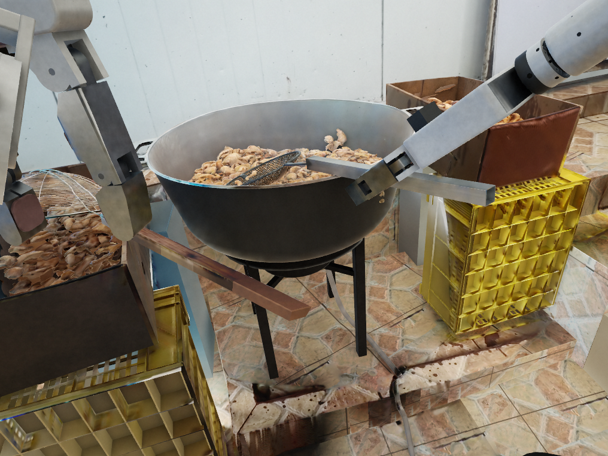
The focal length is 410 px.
the spot at pixel (x=479, y=289) z-depth ... 1132 mm
the wire skimmer @ (x=289, y=305) z-depth ... 540 mm
the long grey metal utensil @ (x=355, y=172) z-depth ... 654 mm
